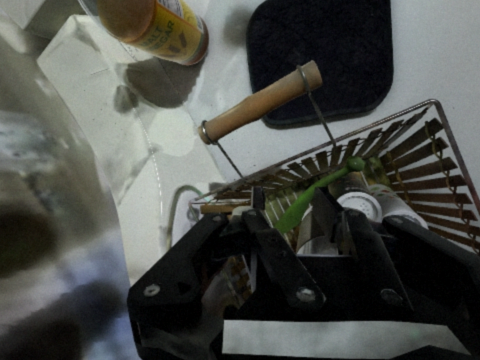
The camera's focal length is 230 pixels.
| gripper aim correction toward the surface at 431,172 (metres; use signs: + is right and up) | (+0.146, +0.001) |
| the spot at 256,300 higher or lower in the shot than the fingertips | lower |
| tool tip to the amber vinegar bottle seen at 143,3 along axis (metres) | 0.082 |
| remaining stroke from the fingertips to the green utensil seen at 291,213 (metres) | 0.129 |
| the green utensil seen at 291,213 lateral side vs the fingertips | right |
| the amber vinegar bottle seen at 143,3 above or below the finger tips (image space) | above |
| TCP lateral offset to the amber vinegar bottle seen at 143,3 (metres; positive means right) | -0.121 |
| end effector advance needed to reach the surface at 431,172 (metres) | 0.056 |
